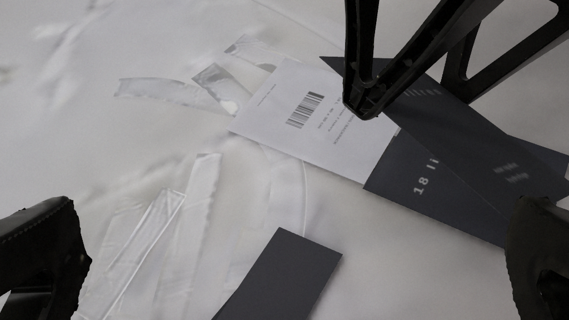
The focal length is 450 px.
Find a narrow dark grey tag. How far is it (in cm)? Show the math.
Location: (275, 278)
Opposite edges: (251, 268), (311, 308)
Apparent span = √((311 - 251)² + (308 - 268)²) = 72 px
Physical span ≈ 3.7 cm
Depth = focal length · physical span / apparent span = 450 · 3.7 / 72 = 23.1 cm
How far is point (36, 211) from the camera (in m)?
0.08
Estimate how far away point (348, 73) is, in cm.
17.3
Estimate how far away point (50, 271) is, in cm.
7.6
